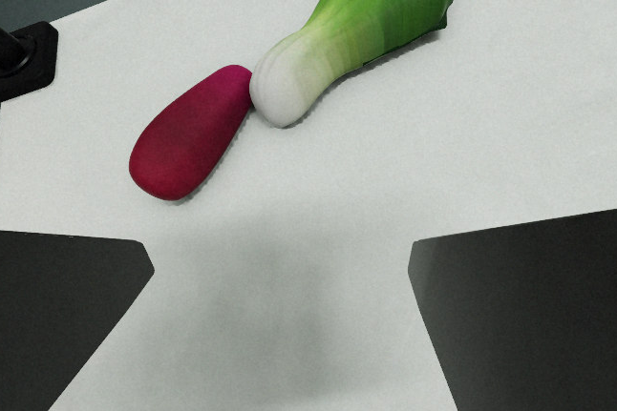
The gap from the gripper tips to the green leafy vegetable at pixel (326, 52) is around 0.155 meters.
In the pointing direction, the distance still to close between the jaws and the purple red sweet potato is 0.120 meters.
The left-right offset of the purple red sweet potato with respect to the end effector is 0.071 meters to the left.
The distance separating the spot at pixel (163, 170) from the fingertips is 0.131 meters.
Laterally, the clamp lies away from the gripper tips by 0.262 meters to the left.
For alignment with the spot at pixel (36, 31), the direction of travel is left.
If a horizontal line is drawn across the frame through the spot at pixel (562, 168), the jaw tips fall below it.
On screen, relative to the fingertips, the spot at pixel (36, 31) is higher.
